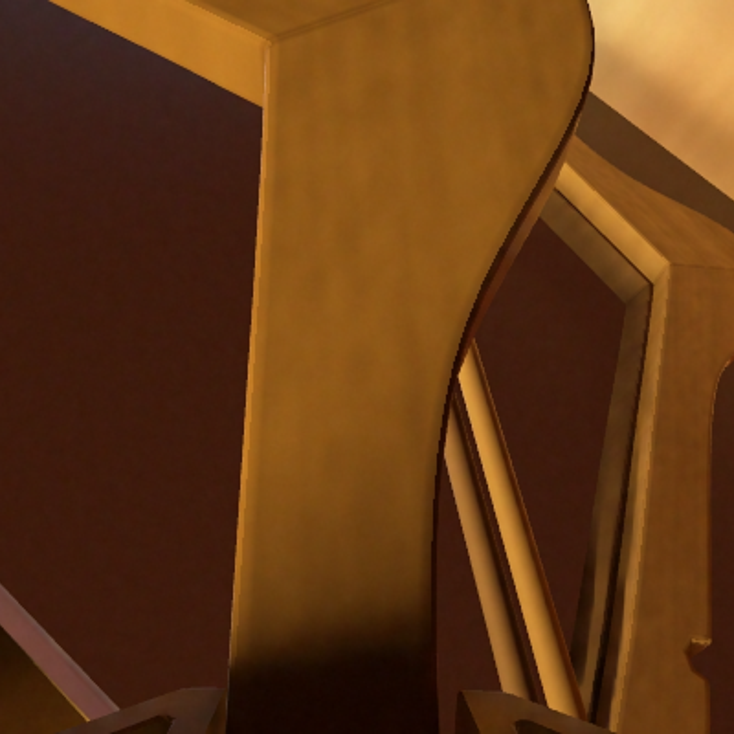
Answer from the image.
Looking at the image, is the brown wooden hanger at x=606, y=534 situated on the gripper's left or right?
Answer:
right
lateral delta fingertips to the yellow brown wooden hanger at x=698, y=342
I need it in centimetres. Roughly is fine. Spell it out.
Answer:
thirteen centimetres to the right
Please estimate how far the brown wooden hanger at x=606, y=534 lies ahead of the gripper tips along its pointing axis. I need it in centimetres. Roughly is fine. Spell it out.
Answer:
fifteen centimetres
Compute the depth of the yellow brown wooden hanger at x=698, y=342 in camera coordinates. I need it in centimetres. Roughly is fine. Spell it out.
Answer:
thirty-two centimetres
